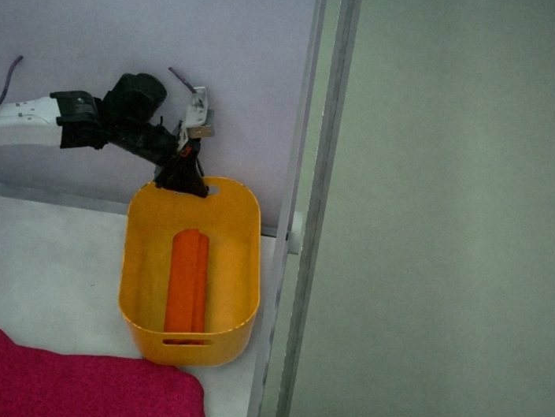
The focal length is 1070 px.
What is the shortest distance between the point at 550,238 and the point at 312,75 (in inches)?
58.92

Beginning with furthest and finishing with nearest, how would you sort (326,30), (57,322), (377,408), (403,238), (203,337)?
(326,30), (403,238), (377,408), (57,322), (203,337)

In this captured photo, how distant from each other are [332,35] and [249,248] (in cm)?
171.6

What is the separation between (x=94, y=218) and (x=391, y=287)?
111.6 cm

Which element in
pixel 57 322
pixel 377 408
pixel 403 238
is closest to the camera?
pixel 57 322

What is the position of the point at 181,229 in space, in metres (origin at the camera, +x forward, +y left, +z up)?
(1.840, 0.164, -0.036)

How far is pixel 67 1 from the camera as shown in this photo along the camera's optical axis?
1591 mm

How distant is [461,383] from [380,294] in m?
0.312

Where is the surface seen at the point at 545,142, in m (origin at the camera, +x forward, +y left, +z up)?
(3.167, -0.791, 0.195)

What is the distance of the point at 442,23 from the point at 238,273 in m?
1.921

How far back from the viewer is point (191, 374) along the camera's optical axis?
5.504 feet

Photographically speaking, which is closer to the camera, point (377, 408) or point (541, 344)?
point (377, 408)

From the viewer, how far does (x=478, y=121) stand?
10.496ft

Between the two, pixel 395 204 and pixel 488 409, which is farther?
pixel 395 204

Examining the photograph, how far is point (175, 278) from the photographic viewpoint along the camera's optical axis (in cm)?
173.6

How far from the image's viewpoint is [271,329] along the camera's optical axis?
1761mm

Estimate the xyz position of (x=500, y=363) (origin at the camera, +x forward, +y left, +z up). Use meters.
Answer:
(2.653, -0.551, -0.382)

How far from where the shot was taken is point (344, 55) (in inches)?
63.74

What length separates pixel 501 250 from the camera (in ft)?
9.468

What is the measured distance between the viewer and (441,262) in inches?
111.78

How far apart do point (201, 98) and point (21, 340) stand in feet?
1.549

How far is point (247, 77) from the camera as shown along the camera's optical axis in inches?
65.17

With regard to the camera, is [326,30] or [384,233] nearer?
[384,233]
